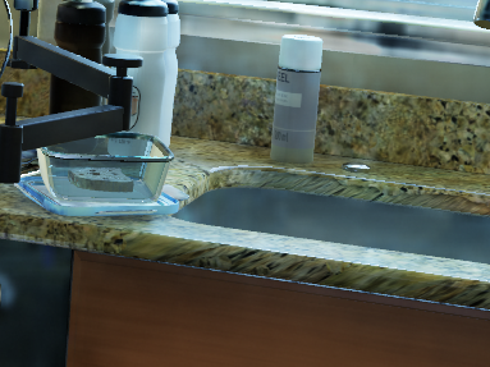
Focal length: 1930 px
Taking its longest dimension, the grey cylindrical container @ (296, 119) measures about eighteen centimetres.
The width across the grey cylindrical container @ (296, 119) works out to six centimetres.
